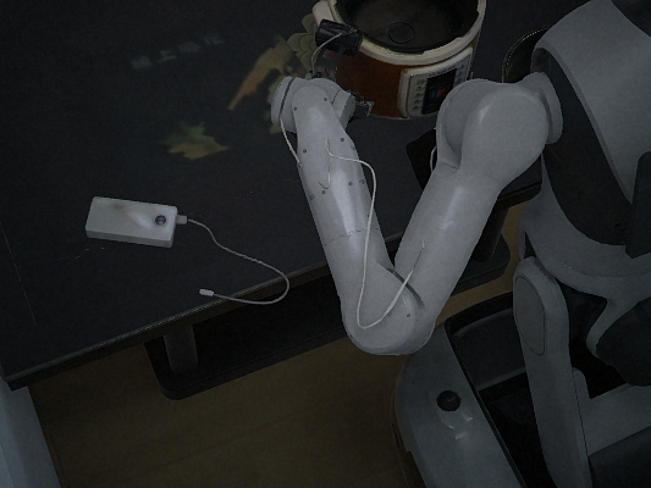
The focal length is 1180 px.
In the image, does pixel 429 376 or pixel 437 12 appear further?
pixel 429 376

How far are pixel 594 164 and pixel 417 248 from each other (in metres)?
0.26

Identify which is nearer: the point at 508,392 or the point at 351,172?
the point at 351,172

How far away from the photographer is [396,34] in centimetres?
213.7

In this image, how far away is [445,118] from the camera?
1561 mm

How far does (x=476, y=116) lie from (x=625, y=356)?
56.3 centimetres

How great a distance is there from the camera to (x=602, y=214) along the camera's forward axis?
1667 mm

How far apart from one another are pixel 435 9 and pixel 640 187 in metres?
0.82

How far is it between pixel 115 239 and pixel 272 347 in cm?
73.4

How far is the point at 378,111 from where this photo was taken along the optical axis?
213.5 centimetres

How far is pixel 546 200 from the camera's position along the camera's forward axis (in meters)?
1.79

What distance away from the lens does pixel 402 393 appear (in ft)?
7.81

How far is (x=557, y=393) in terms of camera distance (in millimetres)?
2002

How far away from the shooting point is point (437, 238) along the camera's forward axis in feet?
4.99

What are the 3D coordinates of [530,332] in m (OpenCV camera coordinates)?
(0.346, 0.149, 1.996)

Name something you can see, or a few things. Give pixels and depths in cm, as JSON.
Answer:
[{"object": "white power bank cable", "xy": [203, 290], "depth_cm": 199.6}]

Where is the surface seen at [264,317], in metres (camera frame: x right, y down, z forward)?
(-0.141, 0.170, 2.717)

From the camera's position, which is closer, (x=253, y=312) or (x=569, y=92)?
(x=569, y=92)
